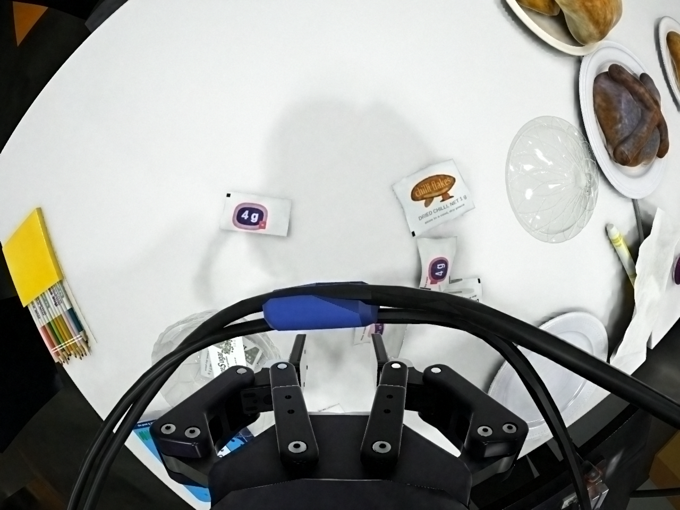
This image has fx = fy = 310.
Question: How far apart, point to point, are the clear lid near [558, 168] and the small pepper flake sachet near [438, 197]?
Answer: 11.4 cm

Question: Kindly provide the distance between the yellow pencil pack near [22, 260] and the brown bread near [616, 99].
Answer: 72.3 cm

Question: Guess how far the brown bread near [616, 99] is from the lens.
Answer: 20.5 cm

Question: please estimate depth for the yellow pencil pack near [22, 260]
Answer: 25.4 cm

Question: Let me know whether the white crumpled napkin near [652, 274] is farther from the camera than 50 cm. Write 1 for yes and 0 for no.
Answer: 0

